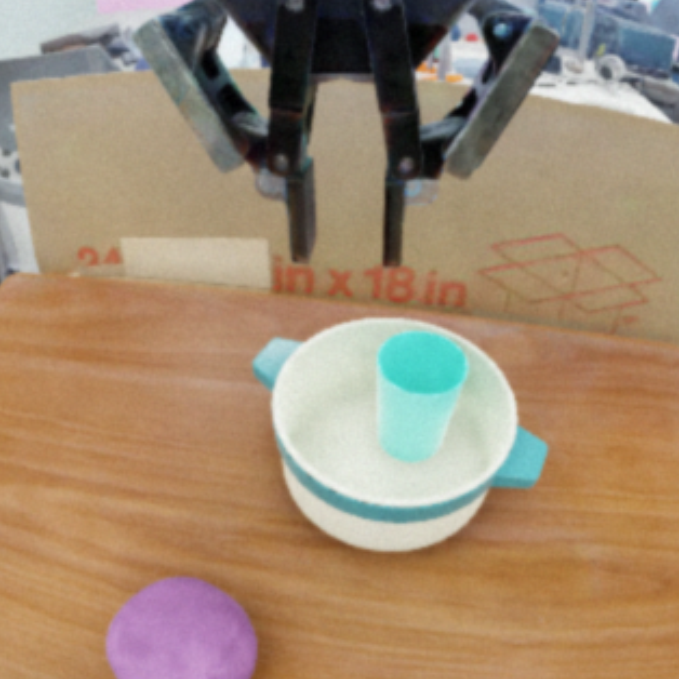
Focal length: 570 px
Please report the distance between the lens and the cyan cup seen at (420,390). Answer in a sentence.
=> It's 33.4 cm away.
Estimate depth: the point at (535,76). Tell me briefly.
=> Around 15.4 cm.
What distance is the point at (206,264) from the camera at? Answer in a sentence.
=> The depth is 45.7 cm.
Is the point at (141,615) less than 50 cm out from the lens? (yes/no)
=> Yes.
